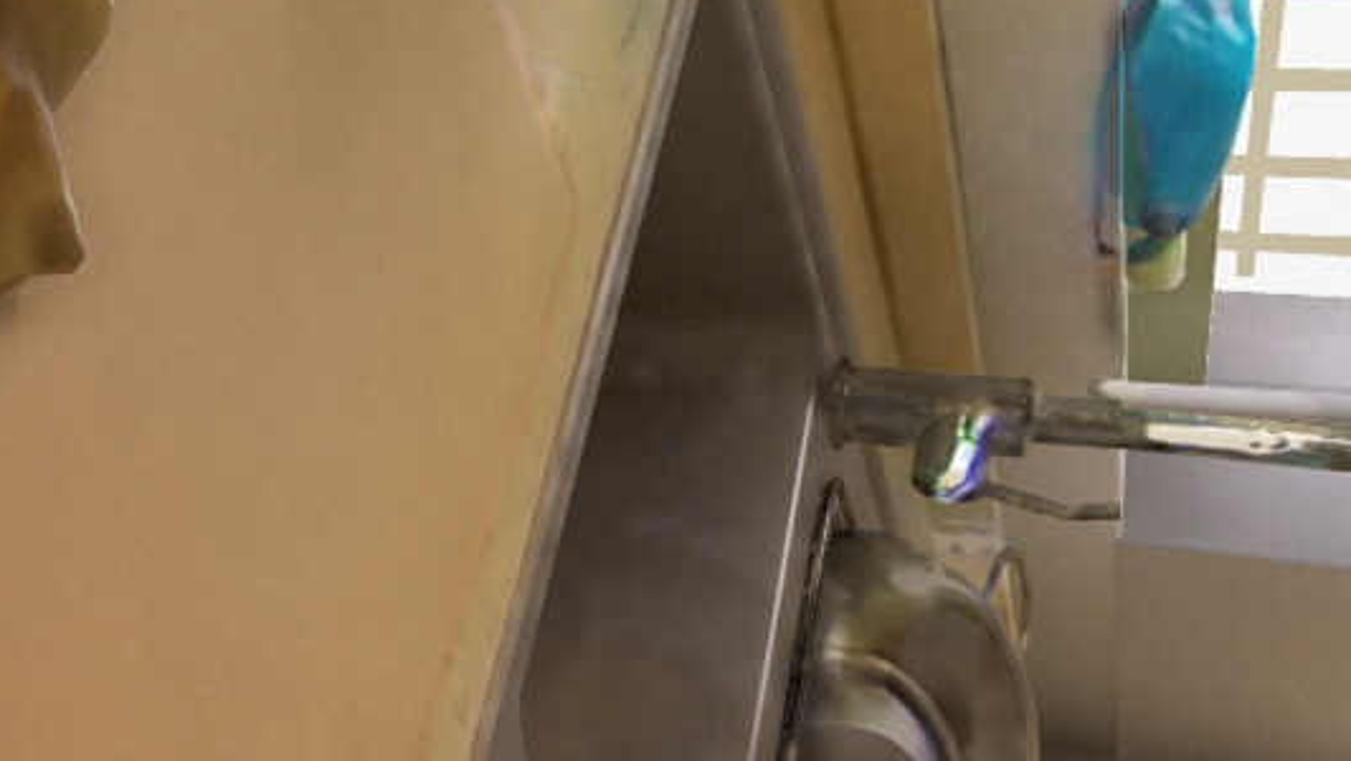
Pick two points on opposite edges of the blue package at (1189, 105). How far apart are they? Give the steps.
True span ≈ 5.9 cm
Endpoints: (1123, 105), (1244, 105)
Apparent span = 1244 - 1123 = 121 px
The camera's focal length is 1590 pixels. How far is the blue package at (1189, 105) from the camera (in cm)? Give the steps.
Depth = focal length * true span / apparent span = 1590 * 5.9 / 121 = 77.5 cm
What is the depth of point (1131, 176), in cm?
84.9
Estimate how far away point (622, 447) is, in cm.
86.1
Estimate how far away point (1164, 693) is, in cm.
147.3
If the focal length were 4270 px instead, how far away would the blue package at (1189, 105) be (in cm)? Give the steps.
Depth = focal length * true span / apparent span = 4270 * 5.9 / 121 = 208.2 cm
